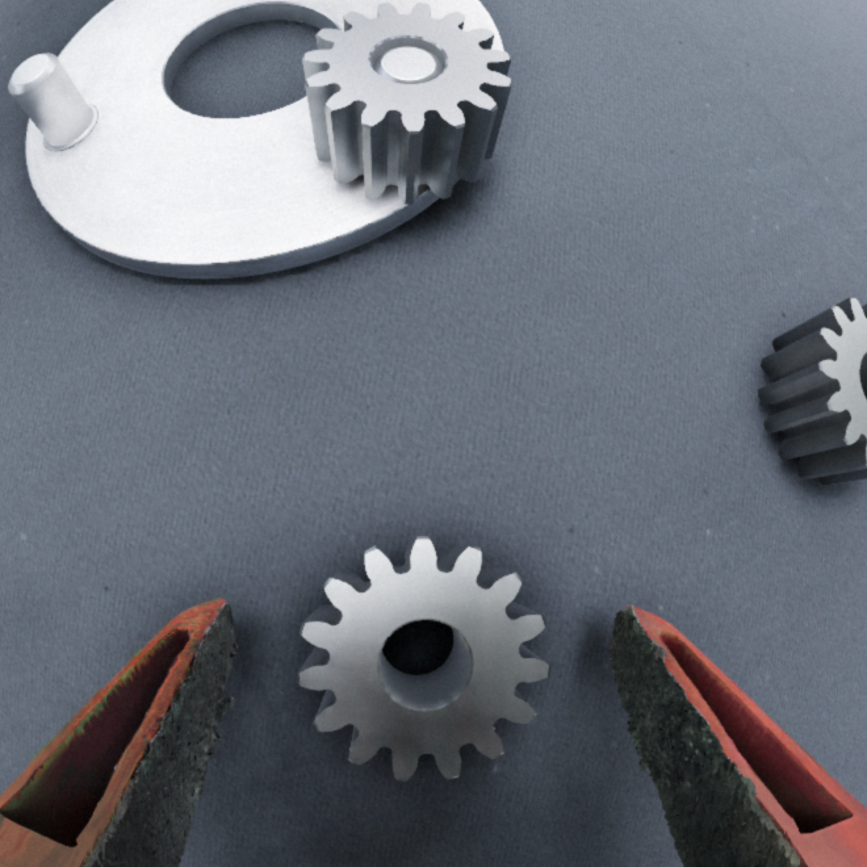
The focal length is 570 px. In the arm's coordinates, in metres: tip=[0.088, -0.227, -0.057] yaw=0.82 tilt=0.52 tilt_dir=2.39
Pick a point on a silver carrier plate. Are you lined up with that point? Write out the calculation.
Silver carrier plate: pixel (147, 180)
Going straight down, the gripper lands at: (418, 637)
Offset right in the image ≈ -0.069 m
Offset up in the image ≈ 0.103 m
Image right, in the arm's axes = (cos(yaw), sin(yaw)) = (cos(0.82), sin(0.82)) = (0.682, 0.731)
Image up, in the arm's axes = (-sin(yaw), cos(yaw)) = (-0.731, 0.682)
Move = offset right * image right + offset up * image up = -0.069 * (0.682, 0.731) + 0.103 * (-0.731, 0.682) = (-0.122, 0.020) m
Target = tip + move = (0.088, -0.227) + (-0.122, 0.020) = (-0.034, -0.207) m
Distance to move = sqrt((-0.122)^2 + 0.020^2) = 0.124 m
Lined up (within 0.02 m)? 0.124 >= 0.02, so no
